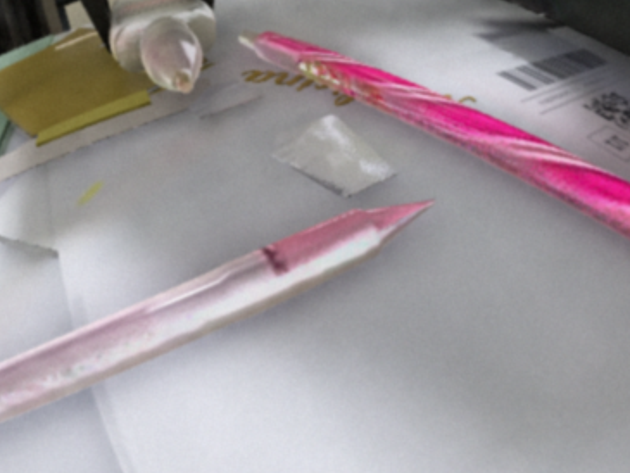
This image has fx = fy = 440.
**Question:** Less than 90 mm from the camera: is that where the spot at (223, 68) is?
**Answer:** no

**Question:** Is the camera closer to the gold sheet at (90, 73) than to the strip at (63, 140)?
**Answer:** no

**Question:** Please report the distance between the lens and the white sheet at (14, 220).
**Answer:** 87 mm or so.

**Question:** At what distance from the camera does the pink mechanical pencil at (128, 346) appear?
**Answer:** Estimated at 56 mm.

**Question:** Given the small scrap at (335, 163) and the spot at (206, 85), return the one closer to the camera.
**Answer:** the small scrap at (335, 163)

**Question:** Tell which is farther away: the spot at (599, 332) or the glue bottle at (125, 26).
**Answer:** I think the glue bottle at (125, 26).

